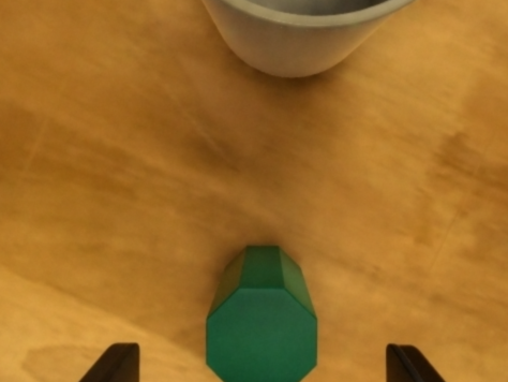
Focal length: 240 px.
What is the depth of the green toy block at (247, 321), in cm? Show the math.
Actual size: about 3.7 cm
Edge pixels: (206, 321), (317, 321)
Size in pixels = 317 - 206 = 111 px
Distance from the camera = focal length * actual size / size in pixels = 240 * 3.7 / 111 = 8.0 cm
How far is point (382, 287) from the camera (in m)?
0.118
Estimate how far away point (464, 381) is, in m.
0.118
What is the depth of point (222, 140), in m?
0.116
